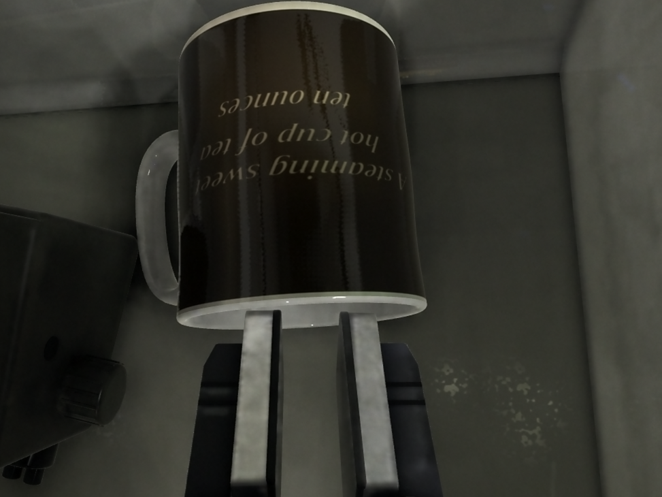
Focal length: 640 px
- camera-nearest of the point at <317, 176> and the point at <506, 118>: The point at <317, 176>
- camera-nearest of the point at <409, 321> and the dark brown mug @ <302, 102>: The dark brown mug @ <302, 102>
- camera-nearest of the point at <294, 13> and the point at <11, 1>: The point at <294, 13>
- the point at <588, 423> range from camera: 10 in
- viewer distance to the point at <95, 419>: 9 in
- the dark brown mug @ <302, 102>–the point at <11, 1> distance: 5 in
